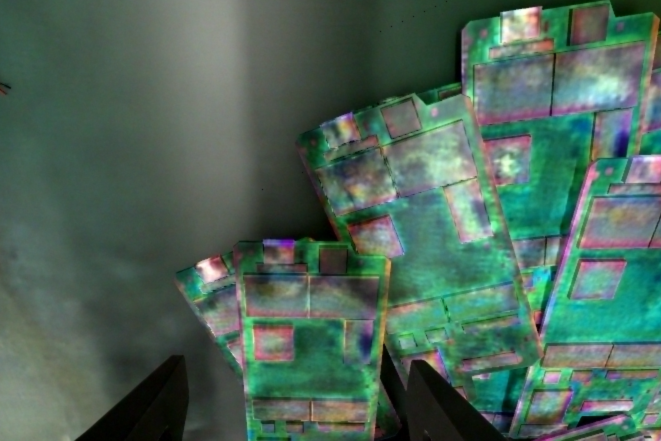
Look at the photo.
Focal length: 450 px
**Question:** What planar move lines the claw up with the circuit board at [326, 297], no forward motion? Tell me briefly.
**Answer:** 0.7 cm to the right and 1.1 cm up, roughly.

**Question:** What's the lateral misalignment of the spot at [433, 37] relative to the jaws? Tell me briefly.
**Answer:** Looks like 3.0 cm to the right.

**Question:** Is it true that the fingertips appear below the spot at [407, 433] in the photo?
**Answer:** No.

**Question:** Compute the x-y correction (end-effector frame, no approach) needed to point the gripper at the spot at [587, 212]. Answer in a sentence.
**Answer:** It needs 6.6 cm to the right and 3.6 cm up.

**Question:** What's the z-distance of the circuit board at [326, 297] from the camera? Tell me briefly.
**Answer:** Maybe 11.5 cm.

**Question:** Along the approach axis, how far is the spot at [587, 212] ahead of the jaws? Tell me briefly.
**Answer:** Around 1.4 cm forward.

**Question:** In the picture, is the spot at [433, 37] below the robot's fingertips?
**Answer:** No.

